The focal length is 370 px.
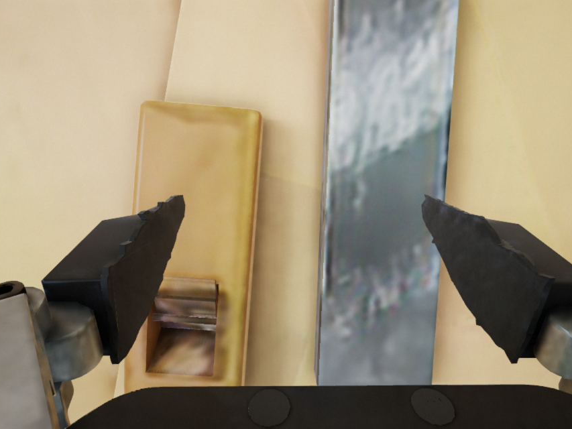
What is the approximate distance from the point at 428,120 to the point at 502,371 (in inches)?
5.76

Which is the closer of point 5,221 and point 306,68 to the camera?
point 306,68

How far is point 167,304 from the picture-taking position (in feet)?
0.571

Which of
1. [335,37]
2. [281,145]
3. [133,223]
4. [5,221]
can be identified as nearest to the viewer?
[133,223]

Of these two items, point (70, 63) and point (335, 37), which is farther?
point (70, 63)

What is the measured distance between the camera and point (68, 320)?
0.217ft

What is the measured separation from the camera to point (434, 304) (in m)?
0.179

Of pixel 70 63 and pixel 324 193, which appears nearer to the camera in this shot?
pixel 324 193

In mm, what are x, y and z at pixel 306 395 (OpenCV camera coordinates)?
(3, 22, 45)

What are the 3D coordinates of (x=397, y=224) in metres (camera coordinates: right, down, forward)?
(0.054, 0.005, 0.175)

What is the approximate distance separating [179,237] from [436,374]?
158 mm

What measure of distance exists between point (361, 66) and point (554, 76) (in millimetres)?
107

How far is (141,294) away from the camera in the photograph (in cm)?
8.6

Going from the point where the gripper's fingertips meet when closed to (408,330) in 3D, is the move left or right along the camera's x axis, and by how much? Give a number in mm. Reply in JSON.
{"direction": "right", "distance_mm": 54}

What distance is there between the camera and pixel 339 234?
175 millimetres

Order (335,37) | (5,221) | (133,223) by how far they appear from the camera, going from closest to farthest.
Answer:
1. (133,223)
2. (335,37)
3. (5,221)

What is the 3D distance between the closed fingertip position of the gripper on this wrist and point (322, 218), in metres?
0.050

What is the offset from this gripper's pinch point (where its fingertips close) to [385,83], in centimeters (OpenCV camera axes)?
(4.0, -5.4, 3.6)

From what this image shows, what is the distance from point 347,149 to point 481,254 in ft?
0.307

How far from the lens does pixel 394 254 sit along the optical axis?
0.176 m

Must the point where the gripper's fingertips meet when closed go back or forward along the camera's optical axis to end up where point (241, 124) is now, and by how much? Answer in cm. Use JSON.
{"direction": "forward", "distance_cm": 3.5}

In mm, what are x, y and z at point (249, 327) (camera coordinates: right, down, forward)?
(-20, 61, 199)

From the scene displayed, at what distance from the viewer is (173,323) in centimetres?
18.3

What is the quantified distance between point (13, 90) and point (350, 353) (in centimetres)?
22.9

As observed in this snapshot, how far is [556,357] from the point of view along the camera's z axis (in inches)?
2.66

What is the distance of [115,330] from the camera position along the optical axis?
0.236ft

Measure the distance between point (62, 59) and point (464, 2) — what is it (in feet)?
0.706
